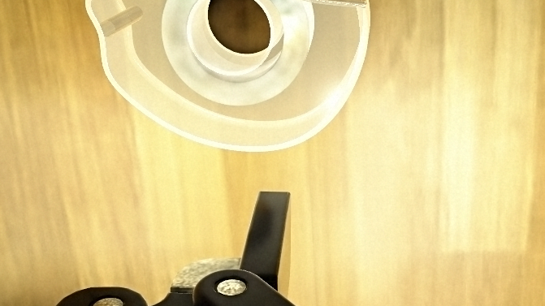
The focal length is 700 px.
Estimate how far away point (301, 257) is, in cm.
22.9
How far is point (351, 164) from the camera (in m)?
0.22
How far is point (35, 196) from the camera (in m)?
0.23
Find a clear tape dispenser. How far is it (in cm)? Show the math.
Position in the image: (203, 79)
Endpoints: (98, 34), (368, 34)
Apparent size = 368 - 98 = 270 px
Physical size: about 7.0 cm
Distance = focal length * physical size / apparent size = 700 * 7.0 / 270 = 18.1 cm
